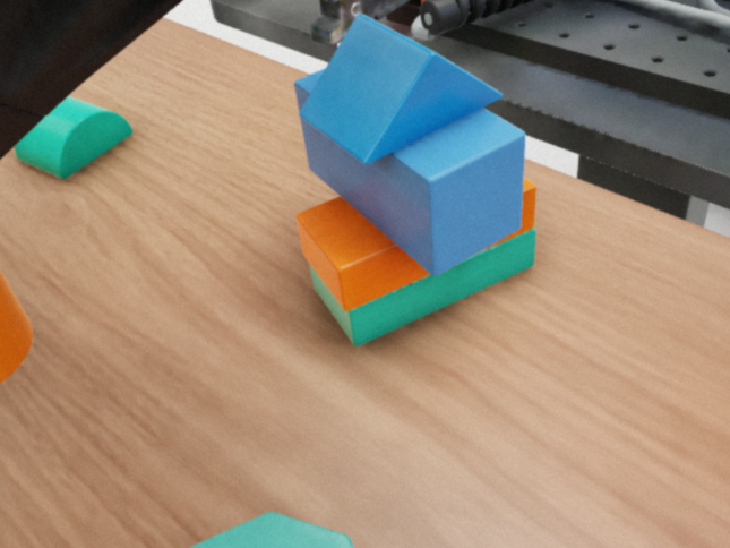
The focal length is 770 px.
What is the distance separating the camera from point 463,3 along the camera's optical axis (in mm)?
381

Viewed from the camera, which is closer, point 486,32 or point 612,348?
point 612,348

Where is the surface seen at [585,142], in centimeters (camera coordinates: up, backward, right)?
(6.2, -35.9, 10.3)

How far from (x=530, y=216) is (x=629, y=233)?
4.1cm

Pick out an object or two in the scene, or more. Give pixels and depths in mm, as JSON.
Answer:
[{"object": "small blue triangular block", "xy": [367, 74], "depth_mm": 174}, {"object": "orange rectangular block", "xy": [341, 249], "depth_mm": 195}, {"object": "green rectangular block", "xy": [376, 311], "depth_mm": 206}]

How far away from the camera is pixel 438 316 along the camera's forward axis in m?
0.22

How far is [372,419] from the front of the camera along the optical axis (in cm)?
19.4

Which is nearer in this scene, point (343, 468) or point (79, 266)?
point (343, 468)

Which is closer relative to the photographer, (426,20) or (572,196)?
(572,196)

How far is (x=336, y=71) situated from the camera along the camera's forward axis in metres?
0.18

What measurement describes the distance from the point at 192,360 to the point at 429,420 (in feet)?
0.23

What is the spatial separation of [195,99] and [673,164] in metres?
0.21

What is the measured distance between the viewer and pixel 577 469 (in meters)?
0.18

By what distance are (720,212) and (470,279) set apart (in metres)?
1.30

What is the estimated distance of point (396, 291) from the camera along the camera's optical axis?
0.20m

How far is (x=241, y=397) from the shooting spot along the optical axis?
0.666ft

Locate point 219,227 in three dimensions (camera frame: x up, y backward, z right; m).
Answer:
(0.016, -0.256, -0.049)

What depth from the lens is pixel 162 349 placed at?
21.8 centimetres
